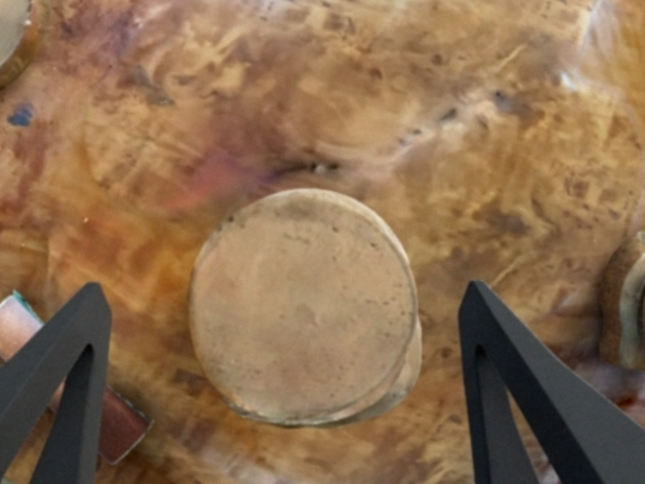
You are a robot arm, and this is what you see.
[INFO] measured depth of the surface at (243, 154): 25cm
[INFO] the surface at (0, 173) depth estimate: 24cm
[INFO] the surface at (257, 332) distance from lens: 16cm
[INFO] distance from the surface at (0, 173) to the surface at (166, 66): 11cm
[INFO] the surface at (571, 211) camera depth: 26cm
